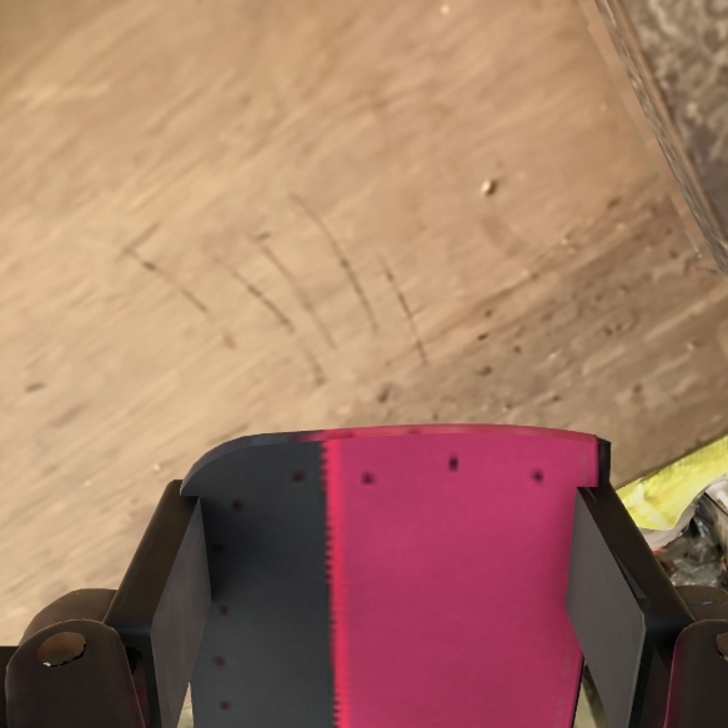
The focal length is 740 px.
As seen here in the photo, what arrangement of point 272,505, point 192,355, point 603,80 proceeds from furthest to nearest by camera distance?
point 192,355
point 603,80
point 272,505

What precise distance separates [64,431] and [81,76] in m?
0.106

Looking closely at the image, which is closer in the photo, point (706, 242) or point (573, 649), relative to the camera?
point (573, 649)

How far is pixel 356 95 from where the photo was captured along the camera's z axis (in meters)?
0.198

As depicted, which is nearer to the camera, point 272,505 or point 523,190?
point 272,505

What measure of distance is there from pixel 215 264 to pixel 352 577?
11.9 centimetres

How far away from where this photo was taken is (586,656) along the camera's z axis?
0.369 ft

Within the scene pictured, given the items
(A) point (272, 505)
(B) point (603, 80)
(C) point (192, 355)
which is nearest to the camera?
(A) point (272, 505)

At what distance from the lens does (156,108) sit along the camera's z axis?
0.652 ft

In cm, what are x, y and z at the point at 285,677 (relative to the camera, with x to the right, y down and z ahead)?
(-1.4, 5.6, 13.2)

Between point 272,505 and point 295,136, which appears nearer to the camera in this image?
point 272,505

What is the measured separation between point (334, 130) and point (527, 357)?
0.289ft

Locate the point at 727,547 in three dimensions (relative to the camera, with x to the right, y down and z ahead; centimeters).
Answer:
(54.0, 27.3, 110.4)

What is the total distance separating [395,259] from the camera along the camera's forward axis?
0.215m

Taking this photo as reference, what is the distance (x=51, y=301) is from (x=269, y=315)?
64 millimetres

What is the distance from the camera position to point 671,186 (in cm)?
20.8

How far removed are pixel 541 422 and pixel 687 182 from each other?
3.21 inches

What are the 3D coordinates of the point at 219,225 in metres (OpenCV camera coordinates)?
(-0.041, -0.039, 0.210)

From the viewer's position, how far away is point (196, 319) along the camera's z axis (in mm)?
221

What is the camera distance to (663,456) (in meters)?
0.239

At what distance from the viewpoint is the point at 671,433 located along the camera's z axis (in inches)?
9.29

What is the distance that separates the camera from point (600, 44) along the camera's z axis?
19.4 centimetres

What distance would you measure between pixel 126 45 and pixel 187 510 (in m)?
0.137
